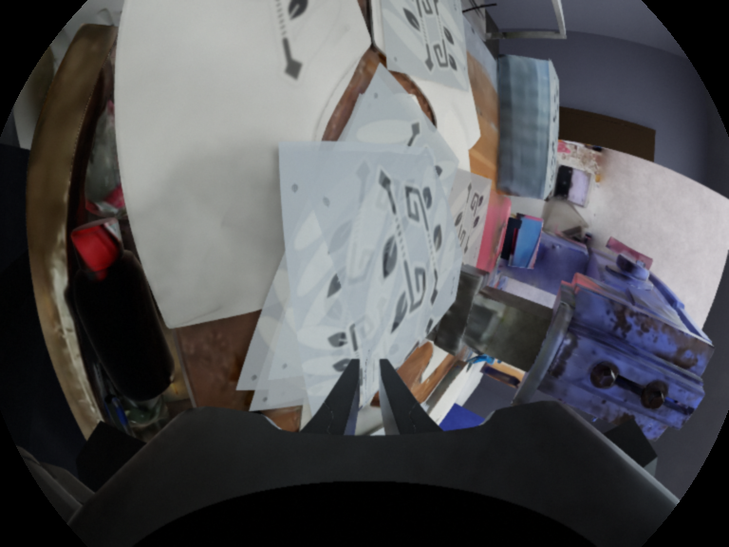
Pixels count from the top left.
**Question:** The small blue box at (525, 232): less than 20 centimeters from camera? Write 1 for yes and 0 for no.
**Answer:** 0

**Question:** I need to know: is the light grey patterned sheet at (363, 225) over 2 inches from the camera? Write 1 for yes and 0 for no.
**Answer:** 1

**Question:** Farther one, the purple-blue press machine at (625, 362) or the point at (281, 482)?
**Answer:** The purple-blue press machine at (625, 362) is further away.

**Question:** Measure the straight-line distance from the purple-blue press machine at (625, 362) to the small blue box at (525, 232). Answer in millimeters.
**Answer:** Roughly 338 millimeters in a straight line.

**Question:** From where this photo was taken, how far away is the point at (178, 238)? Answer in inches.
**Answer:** 3.6 inches or so.

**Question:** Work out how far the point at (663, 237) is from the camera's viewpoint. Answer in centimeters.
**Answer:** About 34.0 centimeters from the camera.

